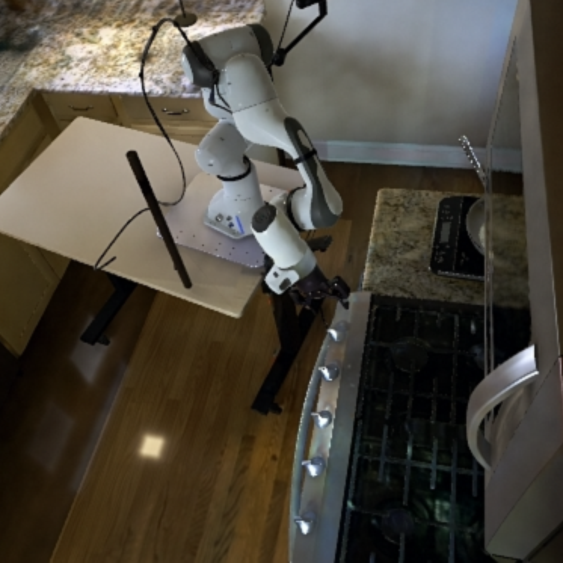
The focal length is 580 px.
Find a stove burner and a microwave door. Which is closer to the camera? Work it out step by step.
Stove burner: pixel (420, 356), depth: about 152.6 cm
Microwave door: pixel (526, 210), depth: about 67.7 cm
Depths: 67.7 < 152.6
Answer: microwave door
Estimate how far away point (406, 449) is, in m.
1.39
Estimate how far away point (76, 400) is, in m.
2.58
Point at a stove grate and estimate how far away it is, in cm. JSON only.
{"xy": [363, 387], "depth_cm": 146.2}
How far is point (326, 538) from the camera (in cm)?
127.1
